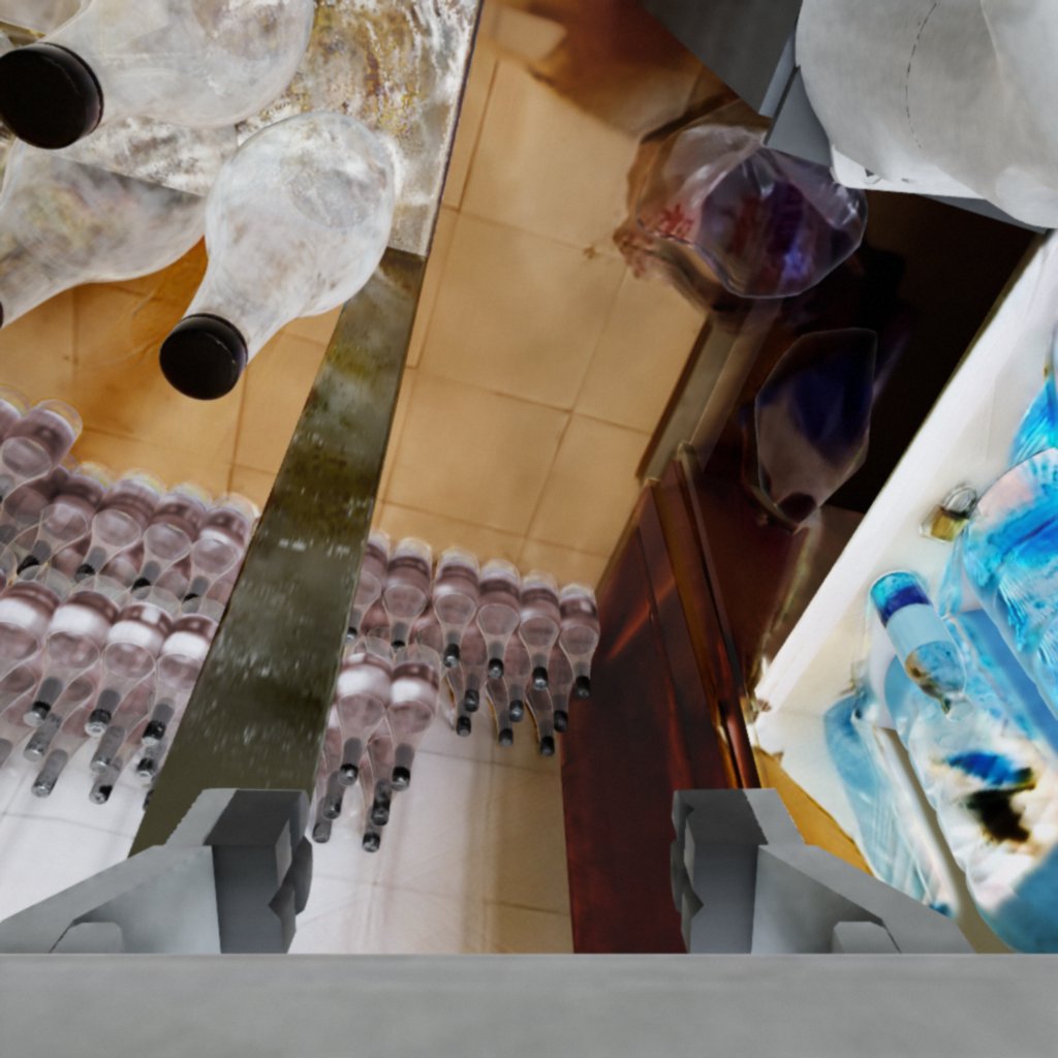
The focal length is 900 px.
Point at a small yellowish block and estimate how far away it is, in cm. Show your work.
Pixel: (945, 521)
Edge pixels: (933, 537), (972, 488)
Apparent size = √((972 - 933)² + (537 - 488)²) = 63 px
Real size ≈ 7.0 cm
Distance = focal length · real size / apparent size = 900 · 7.0 / 63 = 100.0 cm
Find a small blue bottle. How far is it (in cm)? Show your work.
Pixel: (929, 646)
Edge pixels: (894, 649), (945, 624)
Apparent size = √((945 - 894)² + (649 - 624)²) = 57 px
Real size ≈ 6.1 cm
Distance = focal length · real size / apparent size = 900 · 6.1 / 57 = 96.3 cm
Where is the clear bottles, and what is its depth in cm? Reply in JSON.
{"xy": [487, 621], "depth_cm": 183.9}
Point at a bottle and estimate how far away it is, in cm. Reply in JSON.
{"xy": [330, 186], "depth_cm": 44.6}
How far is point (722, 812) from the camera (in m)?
0.124
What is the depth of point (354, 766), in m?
1.490
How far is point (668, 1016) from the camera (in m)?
0.075
